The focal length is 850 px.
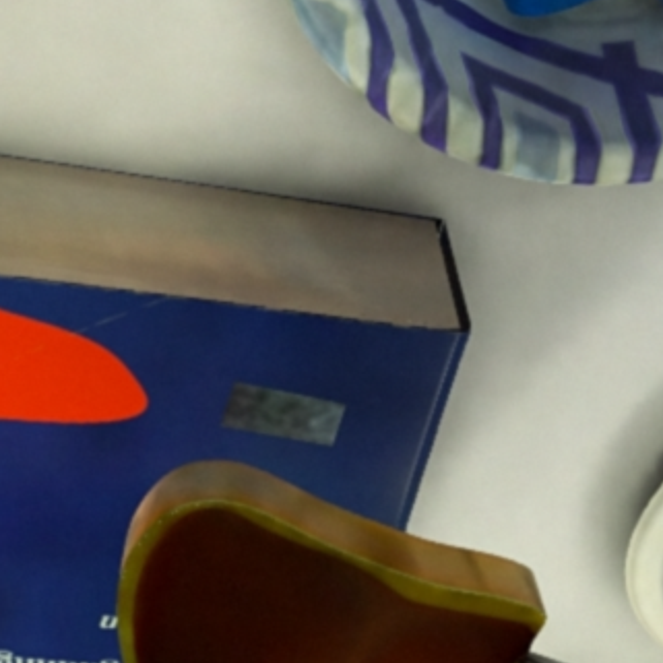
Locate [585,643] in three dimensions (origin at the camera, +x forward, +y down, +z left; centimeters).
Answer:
(33.4, 11.2, -9.2)

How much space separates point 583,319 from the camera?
242 millimetres

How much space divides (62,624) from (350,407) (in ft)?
0.363

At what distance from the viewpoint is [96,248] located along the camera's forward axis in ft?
0.604

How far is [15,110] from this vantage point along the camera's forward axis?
195 mm

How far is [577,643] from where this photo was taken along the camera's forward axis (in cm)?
33.4

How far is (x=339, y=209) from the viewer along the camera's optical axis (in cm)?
21.4

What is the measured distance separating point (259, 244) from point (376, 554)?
0.280 feet

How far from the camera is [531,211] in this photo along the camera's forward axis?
0.721ft

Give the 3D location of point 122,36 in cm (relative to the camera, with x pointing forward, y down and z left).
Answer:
(18.5, -6.8, 4.8)

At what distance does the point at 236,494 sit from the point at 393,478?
91 mm

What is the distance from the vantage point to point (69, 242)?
0.184 metres

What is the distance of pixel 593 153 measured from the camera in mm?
167

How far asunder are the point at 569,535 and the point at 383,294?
14.5 centimetres

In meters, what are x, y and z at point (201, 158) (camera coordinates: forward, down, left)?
(0.205, -0.043, 0.032)

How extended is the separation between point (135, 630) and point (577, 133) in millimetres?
121

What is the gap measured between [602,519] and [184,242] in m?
0.178

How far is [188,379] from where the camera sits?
0.627 feet
